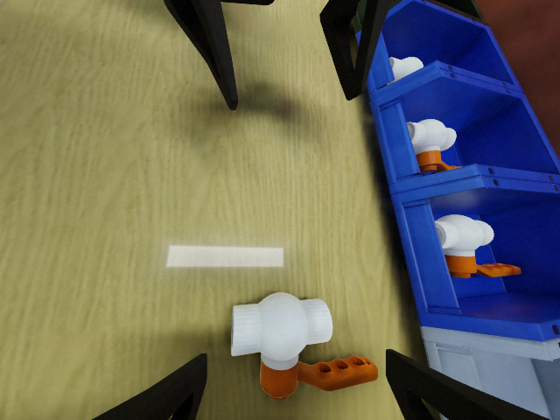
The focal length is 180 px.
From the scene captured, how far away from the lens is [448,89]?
20.2cm

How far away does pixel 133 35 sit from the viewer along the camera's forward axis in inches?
7.89

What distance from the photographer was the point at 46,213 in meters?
0.14

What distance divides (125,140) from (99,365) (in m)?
0.17

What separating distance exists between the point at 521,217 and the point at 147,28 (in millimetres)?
484

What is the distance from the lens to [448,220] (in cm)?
19.5

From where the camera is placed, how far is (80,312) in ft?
0.41

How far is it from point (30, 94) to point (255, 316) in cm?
26.4

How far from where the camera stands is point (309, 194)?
7.81 inches

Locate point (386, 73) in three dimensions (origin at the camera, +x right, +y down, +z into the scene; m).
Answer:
(0.131, -0.169, 0.227)

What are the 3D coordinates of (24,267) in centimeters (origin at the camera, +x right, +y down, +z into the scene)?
(-17.6, 3.9, 12.6)

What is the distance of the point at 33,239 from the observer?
5.18 inches

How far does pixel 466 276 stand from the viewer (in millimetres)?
190

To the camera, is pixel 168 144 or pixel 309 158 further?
pixel 309 158

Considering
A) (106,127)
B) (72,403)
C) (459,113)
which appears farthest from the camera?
(459,113)

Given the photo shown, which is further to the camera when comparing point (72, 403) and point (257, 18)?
point (257, 18)

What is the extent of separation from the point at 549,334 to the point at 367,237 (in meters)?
0.13
